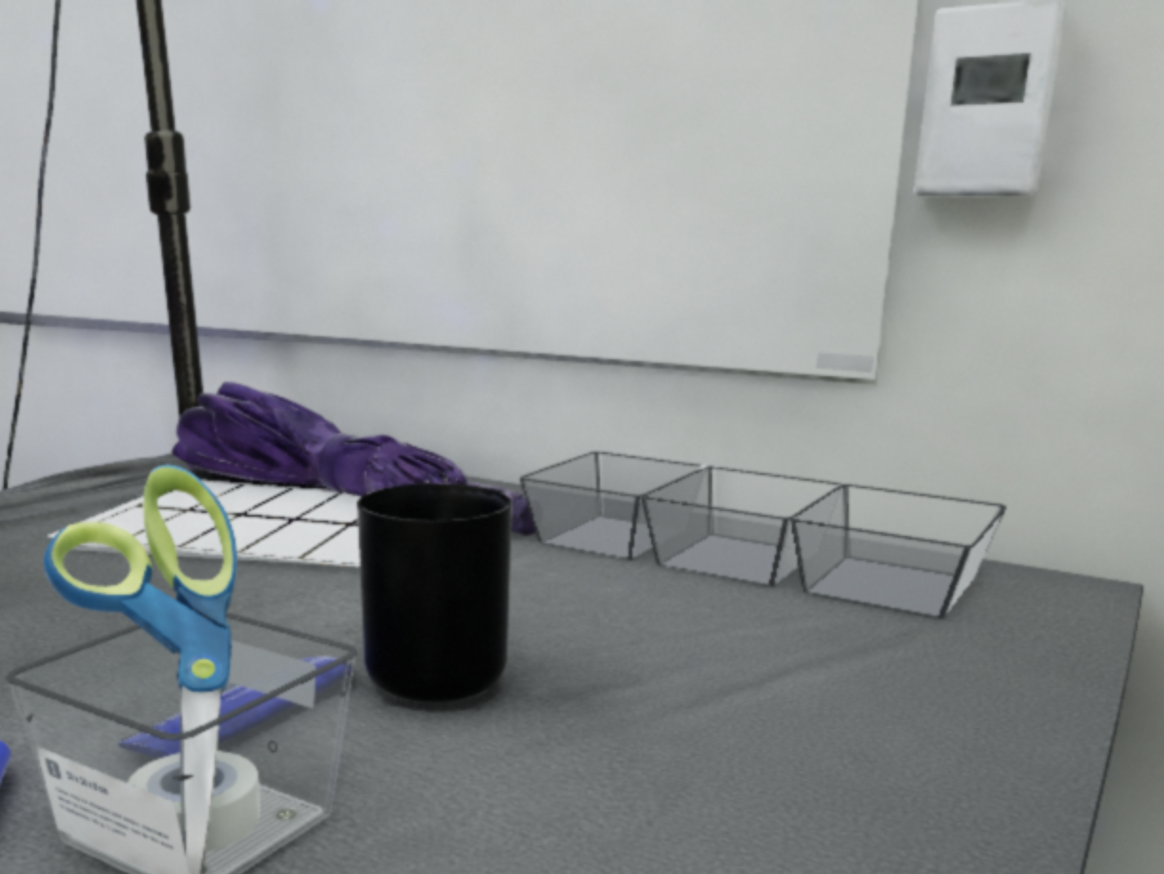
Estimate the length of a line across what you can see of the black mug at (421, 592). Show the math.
True size ≈ 7.8 cm
Edges: (361, 592), (508, 592)
Apparent size = 508 - 361 = 147 px
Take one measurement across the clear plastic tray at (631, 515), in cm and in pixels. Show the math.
True size ≈ 32.7 cm
Edges: (526, 502), (979, 562)
Apparent size = √((979 - 526)² + (562 - 502)²) = 457 px
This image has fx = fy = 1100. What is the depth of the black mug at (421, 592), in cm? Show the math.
Distance from the camera = focal length × true size / apparent size = 1100 × 7.8 / 147 = 58.4 cm
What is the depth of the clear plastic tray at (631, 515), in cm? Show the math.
Distance from the camera = focal length × true size / apparent size = 1100 × 32.7 / 457 = 78.7 cm
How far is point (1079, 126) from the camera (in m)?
0.749
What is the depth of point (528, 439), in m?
1.059
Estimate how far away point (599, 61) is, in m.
0.930
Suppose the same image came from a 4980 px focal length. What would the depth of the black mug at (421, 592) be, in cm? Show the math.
Distance from the camera = focal length × true size / apparent size = 4980 × 7.8 / 147 = 264.2 cm
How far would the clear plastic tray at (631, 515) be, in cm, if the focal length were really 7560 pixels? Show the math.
Distance from the camera = focal length × true size / apparent size = 7560 × 32.7 / 457 = 540.9 cm
